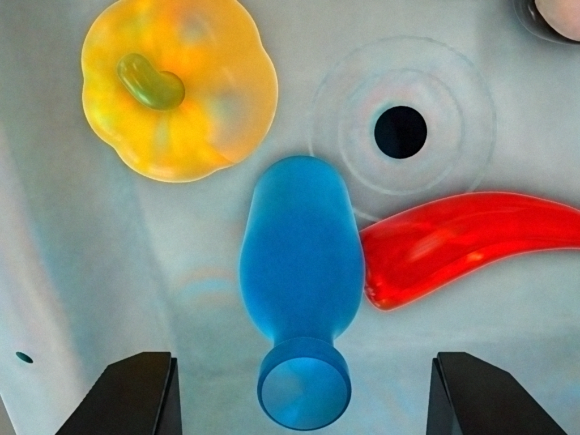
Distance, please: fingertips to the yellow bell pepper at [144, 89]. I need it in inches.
2.8

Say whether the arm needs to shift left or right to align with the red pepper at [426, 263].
right

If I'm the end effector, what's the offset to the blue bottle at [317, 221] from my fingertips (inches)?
right 0.2, then up 0.7, then forward 1.9

